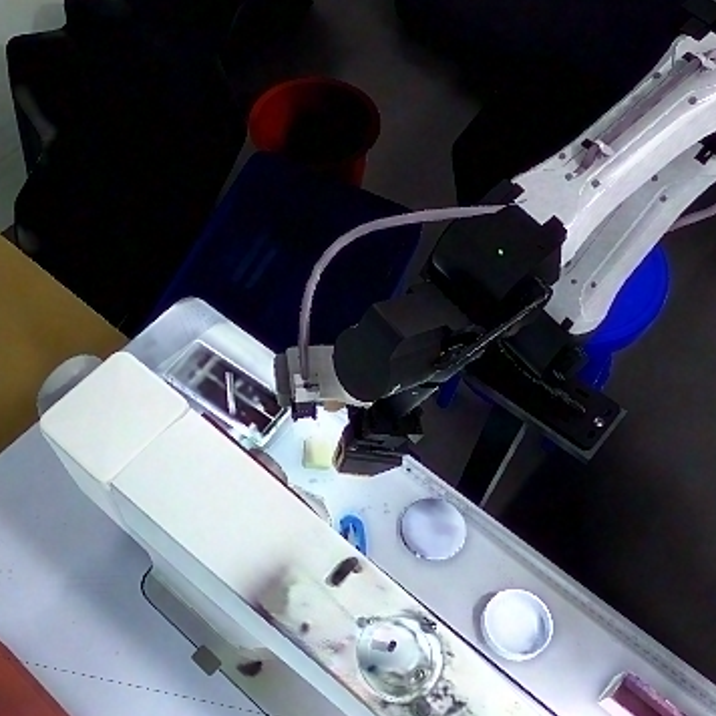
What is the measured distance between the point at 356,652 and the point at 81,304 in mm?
780

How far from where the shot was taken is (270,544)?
56.5cm

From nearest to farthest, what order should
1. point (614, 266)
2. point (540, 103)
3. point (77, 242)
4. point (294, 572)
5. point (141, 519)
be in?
point (294, 572), point (141, 519), point (614, 266), point (77, 242), point (540, 103)

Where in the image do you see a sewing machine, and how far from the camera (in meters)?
[435, 706], 0.511 meters

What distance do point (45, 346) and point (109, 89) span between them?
545 mm

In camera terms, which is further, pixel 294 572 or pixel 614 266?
pixel 614 266

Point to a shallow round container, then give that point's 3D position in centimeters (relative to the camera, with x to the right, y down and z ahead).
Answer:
(525, 624), at (16.6, 26.5, 76.8)

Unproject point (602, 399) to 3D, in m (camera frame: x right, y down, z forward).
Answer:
(0.272, 0.048, 0.894)

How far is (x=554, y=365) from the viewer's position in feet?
2.602

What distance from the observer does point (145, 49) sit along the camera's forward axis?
1495mm

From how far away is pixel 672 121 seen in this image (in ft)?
1.851

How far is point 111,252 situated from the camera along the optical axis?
1.251m

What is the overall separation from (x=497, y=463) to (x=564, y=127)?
2.917 feet

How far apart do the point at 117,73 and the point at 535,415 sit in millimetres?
1011

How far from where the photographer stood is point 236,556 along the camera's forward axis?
0.559 meters

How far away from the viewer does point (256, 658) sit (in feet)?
2.406

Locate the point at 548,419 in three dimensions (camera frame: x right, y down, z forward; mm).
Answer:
(209, 70, 877)

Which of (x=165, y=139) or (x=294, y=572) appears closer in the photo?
(x=294, y=572)

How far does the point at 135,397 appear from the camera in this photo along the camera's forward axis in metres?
0.623
